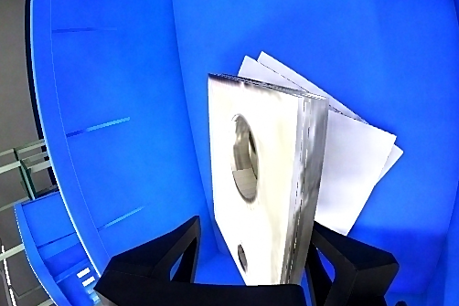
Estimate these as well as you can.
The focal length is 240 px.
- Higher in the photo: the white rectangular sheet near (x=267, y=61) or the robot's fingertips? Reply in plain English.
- The white rectangular sheet near (x=267, y=61) is higher in the photo.
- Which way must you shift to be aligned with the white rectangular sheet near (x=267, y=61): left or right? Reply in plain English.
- The side of the gripper that the white rectangular sheet near (x=267, y=61) is on is the right.
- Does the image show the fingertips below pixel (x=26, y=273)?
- No.
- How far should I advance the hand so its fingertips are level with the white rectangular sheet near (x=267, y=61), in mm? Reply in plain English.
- Ignoring sideways offset, the white rectangular sheet near (x=267, y=61) is ahead of the fingertips along the gripper's pointing direction by 102 mm.
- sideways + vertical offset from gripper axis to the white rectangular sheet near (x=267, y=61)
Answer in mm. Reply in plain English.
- In the gripper's own frame, pointing the fingers straight at the white rectangular sheet near (x=267, y=61) calls for a shift of 17 mm to the right and 97 mm up.
